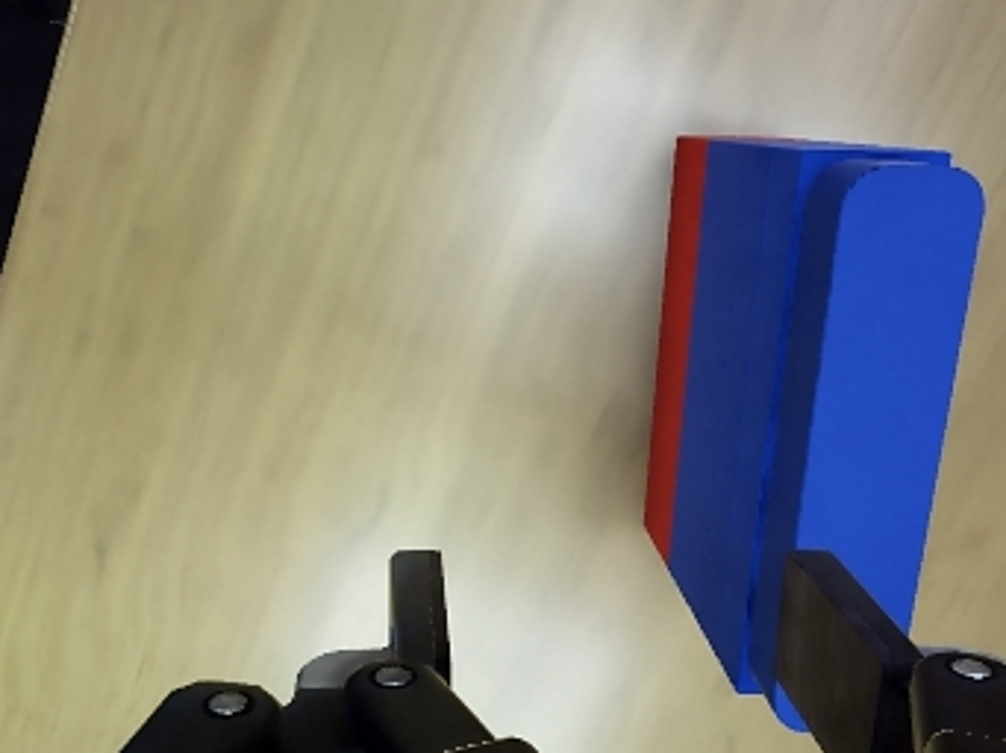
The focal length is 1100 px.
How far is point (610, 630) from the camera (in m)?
0.388
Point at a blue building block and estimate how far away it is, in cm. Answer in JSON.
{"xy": [828, 495], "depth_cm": 22.9}
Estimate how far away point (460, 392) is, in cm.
35.9
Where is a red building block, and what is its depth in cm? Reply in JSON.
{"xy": [680, 207], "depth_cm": 32.6}
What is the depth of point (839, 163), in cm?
22.5
